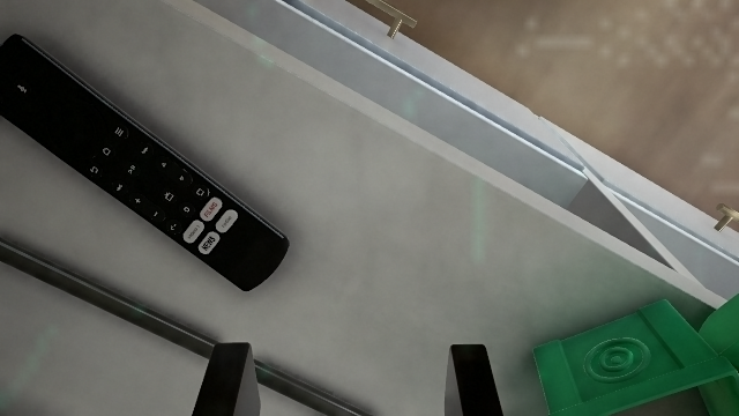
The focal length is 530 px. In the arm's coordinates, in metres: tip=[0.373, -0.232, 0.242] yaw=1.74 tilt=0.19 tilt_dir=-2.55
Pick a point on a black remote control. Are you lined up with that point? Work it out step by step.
Black remote control: pixel (127, 177)
Going straight down, the gripper lands at: (387, 162)
Error right in the picture ≈ -0.121 m
Error up in the picture ≈ -0.005 m
Picture right, in the arm's axes = (cos(yaw), sin(yaw)) = (cos(1.74), sin(1.74)) = (-0.168, 0.986)
Picture up, in the arm's axes = (-sin(yaw), cos(yaw)) = (-0.986, -0.168)
Move = error right × picture right + error up × picture up = -0.121 × (-0.168, 0.986) + (-0.005) × (-0.986, -0.168) = (0.025, -0.118) m
Goal = tip + move = (0.373, -0.232) + (0.025, -0.118) = (0.398, -0.350) m
Length of the move = √(0.025² + (-0.118)²) = 0.121 m
Lined up (within 0.02 m)? 0.121 ≥ 0.02, so no
